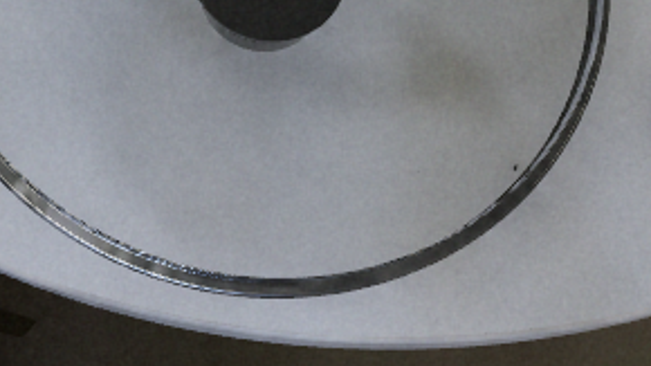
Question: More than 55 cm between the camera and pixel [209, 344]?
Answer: Yes

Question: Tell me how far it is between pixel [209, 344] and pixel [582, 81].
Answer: About 83.1 cm

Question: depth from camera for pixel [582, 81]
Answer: About 31.0 cm

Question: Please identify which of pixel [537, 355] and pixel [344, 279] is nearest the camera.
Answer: Pixel [344, 279]

